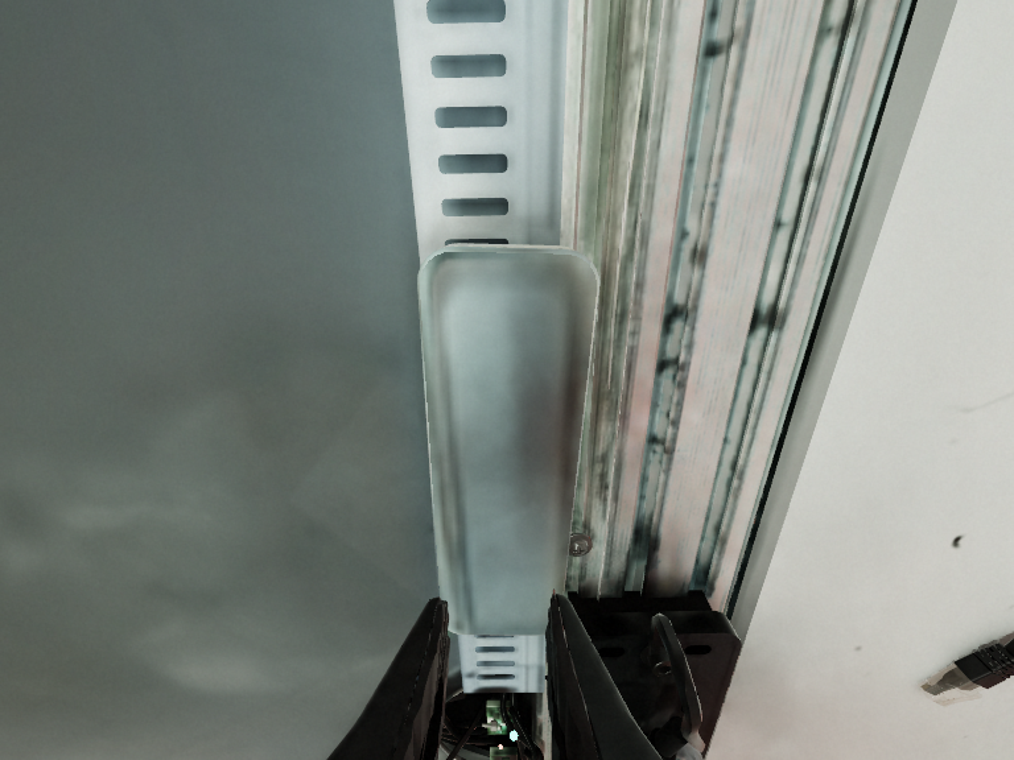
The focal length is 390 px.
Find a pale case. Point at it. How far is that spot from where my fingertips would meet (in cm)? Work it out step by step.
Where the fingertips would meet: at (494, 615), depth ≈ 9.2 cm
Pale case: at (489, 466), depth ≈ 12.2 cm
Ahead = object depth - fingertip depth = 12.2 - 9.2 = 3.0 cm
Right of the fingertips ≈ -0.3 cm
Down from the fingertips ≈ -2.9 cm
Total distance = √(ahead² + right² + down²) = √(3.0² + (-0.3)² + (-2.9)²) = 4.2 cm
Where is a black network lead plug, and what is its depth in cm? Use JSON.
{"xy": [964, 676], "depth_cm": 18.7}
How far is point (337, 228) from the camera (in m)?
0.119
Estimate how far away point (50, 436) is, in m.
0.148
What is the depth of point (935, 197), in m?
0.111
